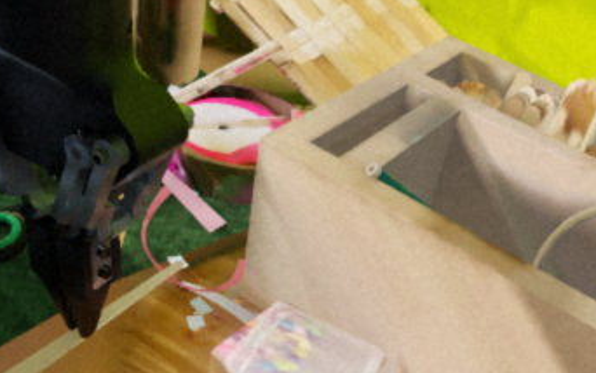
| nearer of the wooden stick panel seen at (318, 13) and the spot at pixel (431, 227) | spot at pixel (431, 227) |
| line length the spot at pixel (431, 227) to the wooden stick panel seen at (318, 13) (inches) | 9.6 |
| distance camera to the spot at pixel (155, 142) (inches) | 9.6 |
| camera range to the spot at pixel (295, 180) (inches) | 13.3 |
| the spot at pixel (502, 354) camera depth (inches) | 12.2 |
| the spot at pixel (562, 333) depth (from camera) (inches) | 11.3 |
